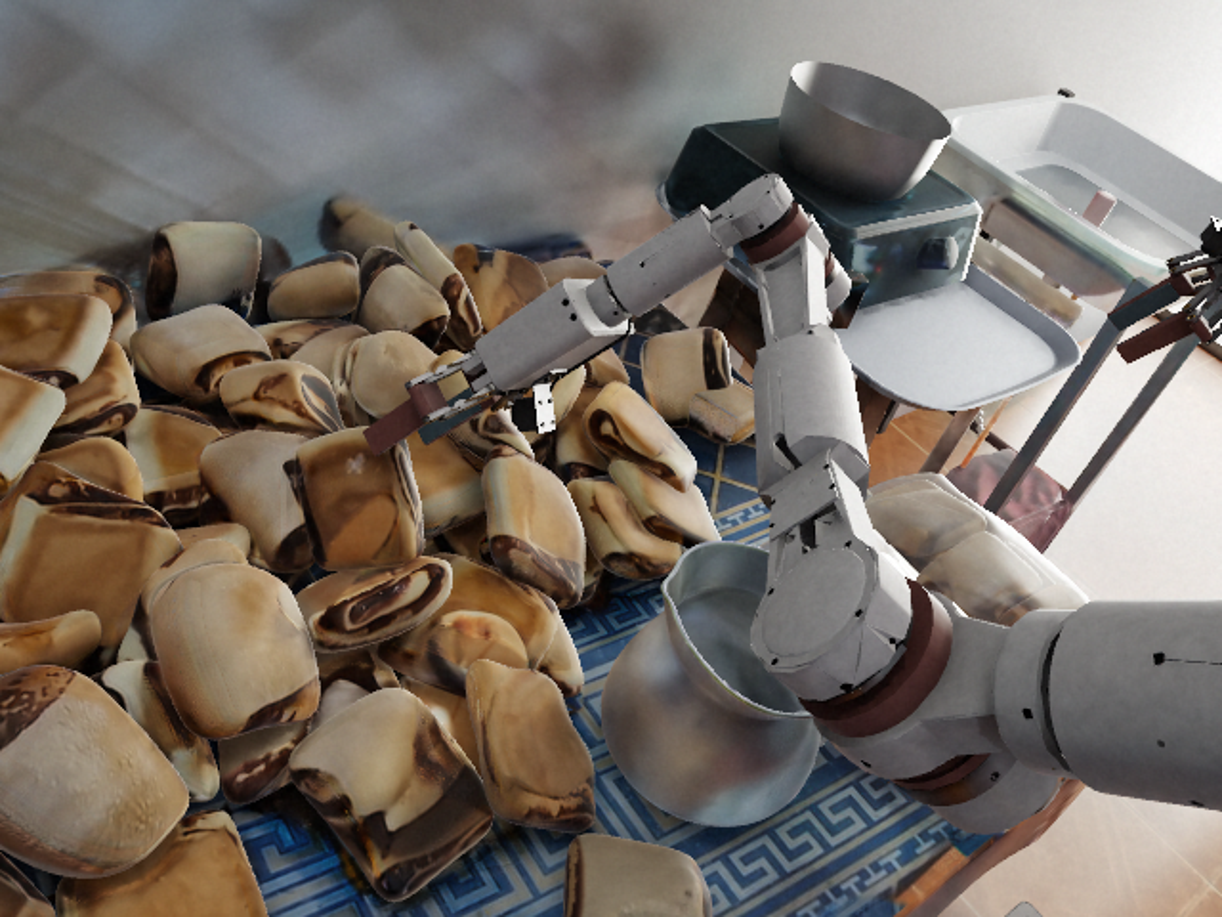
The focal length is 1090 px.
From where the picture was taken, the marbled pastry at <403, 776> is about 73 cm away.
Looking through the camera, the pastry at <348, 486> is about 83 cm away.
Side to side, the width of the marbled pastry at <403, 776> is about 10 cm.
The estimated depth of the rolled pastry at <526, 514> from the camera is 89 cm.
